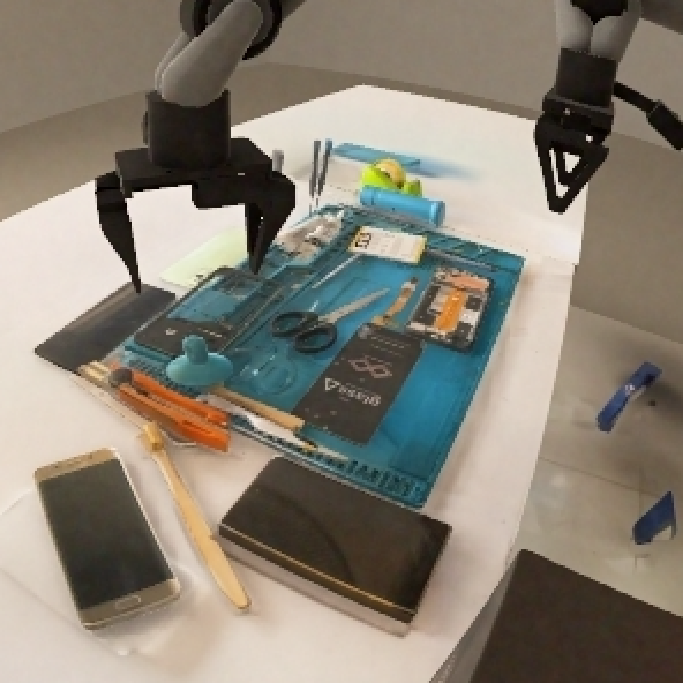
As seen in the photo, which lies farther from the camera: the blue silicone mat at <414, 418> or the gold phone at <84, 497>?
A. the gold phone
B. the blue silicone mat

B.

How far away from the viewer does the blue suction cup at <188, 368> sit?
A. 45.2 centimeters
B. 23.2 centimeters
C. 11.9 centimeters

A.

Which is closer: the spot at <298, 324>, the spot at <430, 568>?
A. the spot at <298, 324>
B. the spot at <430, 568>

B.

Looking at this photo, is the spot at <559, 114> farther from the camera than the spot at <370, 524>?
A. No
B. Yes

B.

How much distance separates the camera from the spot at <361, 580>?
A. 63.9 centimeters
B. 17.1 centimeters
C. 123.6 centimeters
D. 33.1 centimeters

D.

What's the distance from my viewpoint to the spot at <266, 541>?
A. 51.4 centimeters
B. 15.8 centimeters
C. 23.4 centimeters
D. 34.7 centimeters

D.

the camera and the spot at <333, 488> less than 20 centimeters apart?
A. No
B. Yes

A.

